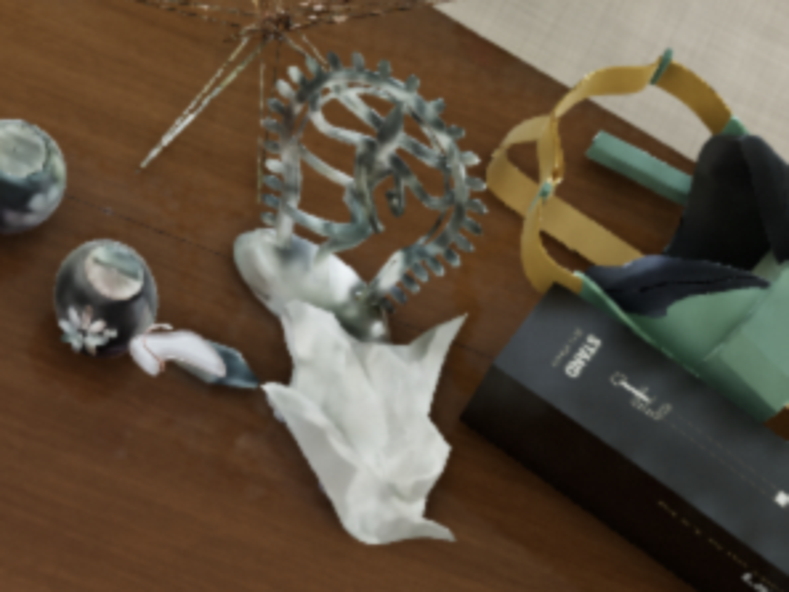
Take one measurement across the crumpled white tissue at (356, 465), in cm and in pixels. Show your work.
Real size ~ 12.0 cm
Opposite edges: (353, 533), (364, 342)
Size in pixels = sqrt((364 - 353)**2 + (533 - 342)**2) = 191 px
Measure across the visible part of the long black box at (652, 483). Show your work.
Real size ~ 10.4 cm
Opposite edges: (617, 533), (718, 392)
Size in pixels = sqrt((718 - 617)**2 + (533 - 392)**2) = 173 px
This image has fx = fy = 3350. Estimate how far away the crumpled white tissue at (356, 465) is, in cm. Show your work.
Depth = focal length * real size / size in pixels = 3350 * 12.0 / 191 = 210.5 cm
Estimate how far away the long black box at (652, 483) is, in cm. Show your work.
Depth = focal length * real size / size in pixels = 3350 * 10.4 / 173 = 201.4 cm
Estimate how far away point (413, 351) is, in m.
2.036
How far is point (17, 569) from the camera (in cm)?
190.6
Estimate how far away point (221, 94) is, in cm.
216.3
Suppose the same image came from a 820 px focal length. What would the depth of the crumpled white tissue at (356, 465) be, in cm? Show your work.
Depth = focal length * real size / size in pixels = 820 * 12.0 / 191 = 51.5 cm
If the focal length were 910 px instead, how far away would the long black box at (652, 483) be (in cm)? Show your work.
Depth = focal length * real size / size in pixels = 910 * 10.4 / 173 = 54.7 cm
